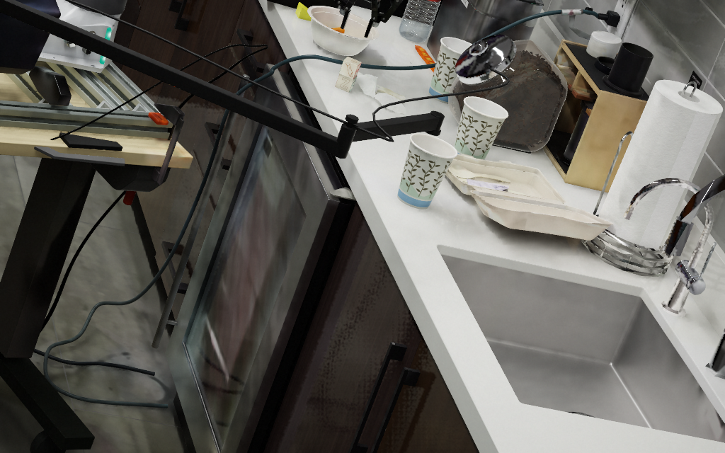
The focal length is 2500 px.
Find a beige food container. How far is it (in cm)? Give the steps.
Position in the image: (545, 216)
Opposite edges: (450, 180), (599, 217)
Size in pixels = sqrt((599 - 450)^2 + (217 - 180)^2) = 154 px
Physical size ≈ 28.2 cm
Distance = focal length * physical size / size in pixels = 2500 * 28.2 / 154 = 457.8 cm
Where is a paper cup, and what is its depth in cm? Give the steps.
Position in the image: (416, 171)
Opposite edges: (419, 208), (435, 137)
Size in pixels = sqrt((435 - 419)^2 + (208 - 137)^2) = 73 px
Physical size ≈ 13.3 cm
Distance = focal length * physical size / size in pixels = 2500 * 13.3 / 73 = 455.5 cm
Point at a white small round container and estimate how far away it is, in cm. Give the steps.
Position in the image: (608, 41)
Opposite edges: (589, 40), (618, 50)
Size in pixels = sqrt((618 - 589)^2 + (50 - 40)^2) = 31 px
Physical size ≈ 6.0 cm
Distance = focal length * physical size / size in pixels = 2500 * 6.0 / 31 = 483.9 cm
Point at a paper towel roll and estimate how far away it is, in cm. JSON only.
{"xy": [663, 153], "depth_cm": 446.4}
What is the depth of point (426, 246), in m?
4.325
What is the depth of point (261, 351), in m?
4.709
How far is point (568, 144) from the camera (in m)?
4.920
